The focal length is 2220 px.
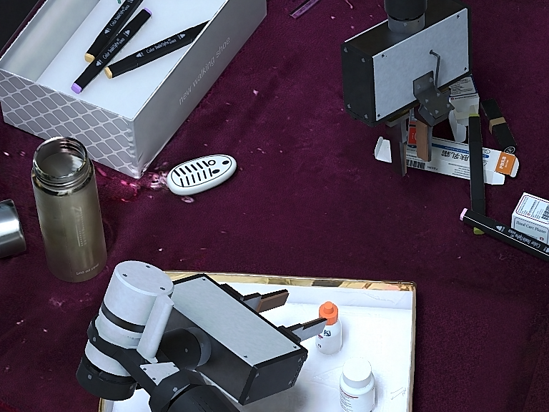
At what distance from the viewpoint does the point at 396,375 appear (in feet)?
7.571

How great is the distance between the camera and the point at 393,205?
245.4cm

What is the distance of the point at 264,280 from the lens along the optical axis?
234.8 centimetres

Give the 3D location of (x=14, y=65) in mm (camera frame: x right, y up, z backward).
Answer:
(-294, 159, -2512)

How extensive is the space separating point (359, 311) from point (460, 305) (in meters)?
0.107

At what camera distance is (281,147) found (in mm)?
2512

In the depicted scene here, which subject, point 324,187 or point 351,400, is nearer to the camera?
point 351,400

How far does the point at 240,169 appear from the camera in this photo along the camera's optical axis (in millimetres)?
2492

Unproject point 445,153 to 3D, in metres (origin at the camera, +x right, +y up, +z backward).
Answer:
(0.191, 0.059, -2.476)

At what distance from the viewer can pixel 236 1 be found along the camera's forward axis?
8.345 ft

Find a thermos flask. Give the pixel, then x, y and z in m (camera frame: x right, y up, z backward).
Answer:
(56, 157), at (-0.228, 0.050, -2.314)

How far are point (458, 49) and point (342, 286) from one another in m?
0.278

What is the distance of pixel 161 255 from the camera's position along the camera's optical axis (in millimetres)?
2419

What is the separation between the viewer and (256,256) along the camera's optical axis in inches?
95.09

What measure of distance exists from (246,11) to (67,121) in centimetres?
26.2

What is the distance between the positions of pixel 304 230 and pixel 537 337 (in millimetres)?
286

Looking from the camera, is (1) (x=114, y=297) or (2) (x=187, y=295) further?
(2) (x=187, y=295)

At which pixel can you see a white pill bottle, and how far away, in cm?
(351,396), 224.7 cm

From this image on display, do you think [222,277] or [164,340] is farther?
[222,277]
